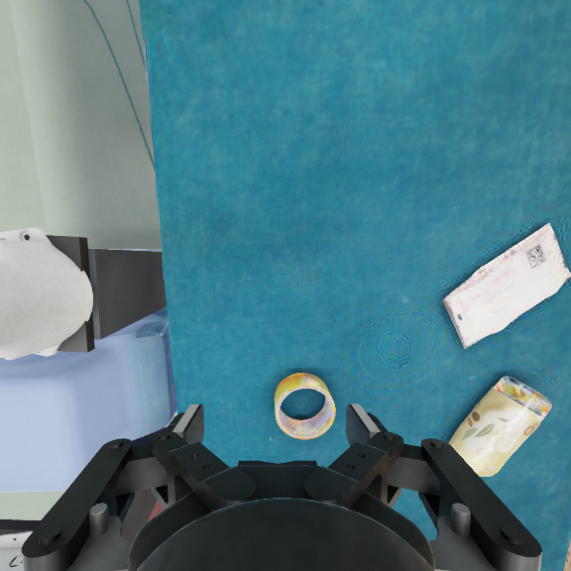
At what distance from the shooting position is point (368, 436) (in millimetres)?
136

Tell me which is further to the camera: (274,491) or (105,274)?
(105,274)

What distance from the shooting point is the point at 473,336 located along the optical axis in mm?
471

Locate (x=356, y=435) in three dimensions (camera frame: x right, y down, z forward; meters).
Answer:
(0.037, 0.081, 0.152)

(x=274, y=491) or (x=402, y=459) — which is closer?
(x=274, y=491)

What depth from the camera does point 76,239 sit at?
1.361ft

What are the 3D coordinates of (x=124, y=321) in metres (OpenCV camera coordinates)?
(-0.297, 0.071, 0.528)

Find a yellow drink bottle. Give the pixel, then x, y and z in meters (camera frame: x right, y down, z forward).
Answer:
(490, 433), at (0.308, 0.229, 0.445)

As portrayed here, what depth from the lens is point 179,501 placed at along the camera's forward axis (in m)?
0.087

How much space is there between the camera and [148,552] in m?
0.067

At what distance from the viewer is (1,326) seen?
0.954 ft

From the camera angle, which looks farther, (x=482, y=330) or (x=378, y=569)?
(x=482, y=330)

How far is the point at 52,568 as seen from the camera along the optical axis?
6.4cm

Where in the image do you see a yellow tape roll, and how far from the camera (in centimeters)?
(299,381), 43.9 centimeters

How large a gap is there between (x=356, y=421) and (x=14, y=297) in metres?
0.371

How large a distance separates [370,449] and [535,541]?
0.159 feet

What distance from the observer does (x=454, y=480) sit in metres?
0.100

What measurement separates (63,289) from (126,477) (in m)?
0.359

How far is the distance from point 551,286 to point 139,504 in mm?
872
